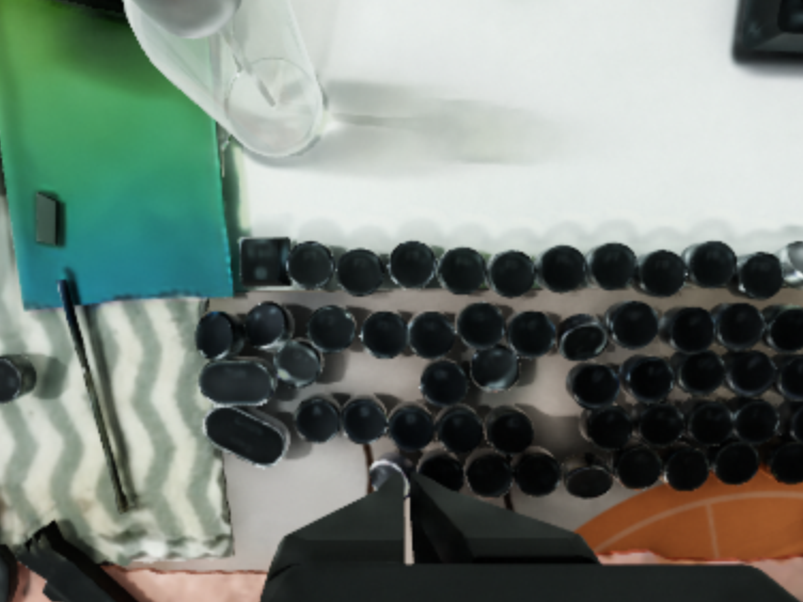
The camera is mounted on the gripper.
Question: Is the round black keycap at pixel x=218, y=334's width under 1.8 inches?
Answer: Yes

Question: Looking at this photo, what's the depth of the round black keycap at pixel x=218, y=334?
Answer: Estimated at 137 millimetres.

